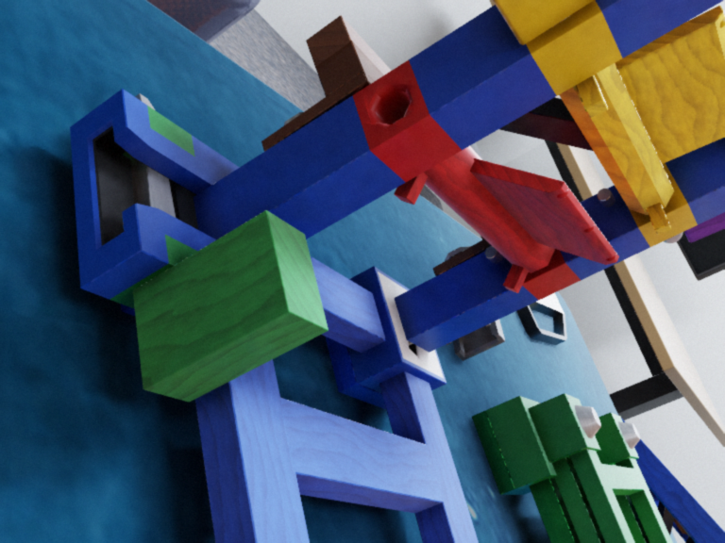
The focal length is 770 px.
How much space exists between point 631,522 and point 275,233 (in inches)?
15.59

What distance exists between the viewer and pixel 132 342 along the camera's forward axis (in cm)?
21.3

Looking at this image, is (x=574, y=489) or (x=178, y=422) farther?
(x=574, y=489)

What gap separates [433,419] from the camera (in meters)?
0.303

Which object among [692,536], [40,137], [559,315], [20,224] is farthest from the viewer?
[559,315]

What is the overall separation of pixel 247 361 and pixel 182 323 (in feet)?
0.058

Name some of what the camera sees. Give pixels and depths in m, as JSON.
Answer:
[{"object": "brown stepped block", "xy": [362, 66], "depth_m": 0.210}, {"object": "green rectangular block", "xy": [259, 295], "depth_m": 0.172}]

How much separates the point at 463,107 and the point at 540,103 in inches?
0.85

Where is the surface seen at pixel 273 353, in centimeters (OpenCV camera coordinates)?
(-2.1, 2.0, 18.2)

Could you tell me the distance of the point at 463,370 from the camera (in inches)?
17.74

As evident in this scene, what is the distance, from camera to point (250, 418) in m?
0.197

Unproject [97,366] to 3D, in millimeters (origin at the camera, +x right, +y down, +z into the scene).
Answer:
(-68, 24, 197)

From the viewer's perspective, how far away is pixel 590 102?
194 mm

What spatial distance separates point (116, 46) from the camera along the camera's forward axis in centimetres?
28.0

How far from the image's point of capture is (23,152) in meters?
0.210

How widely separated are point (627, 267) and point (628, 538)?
162.4 cm

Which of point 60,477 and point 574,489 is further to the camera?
point 574,489

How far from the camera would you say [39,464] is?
0.551 ft
